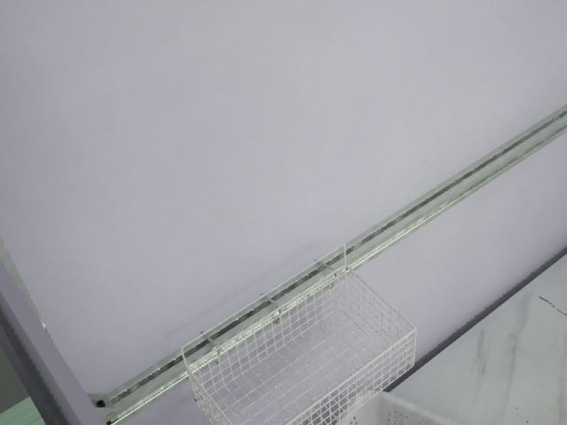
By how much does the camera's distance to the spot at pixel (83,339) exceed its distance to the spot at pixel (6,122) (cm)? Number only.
17.9
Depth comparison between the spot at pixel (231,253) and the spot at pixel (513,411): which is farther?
spot at pixel (513,411)
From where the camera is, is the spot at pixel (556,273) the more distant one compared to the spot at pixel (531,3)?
yes
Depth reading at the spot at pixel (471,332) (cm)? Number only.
137.2
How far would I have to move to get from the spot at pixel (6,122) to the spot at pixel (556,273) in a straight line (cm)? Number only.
117.9
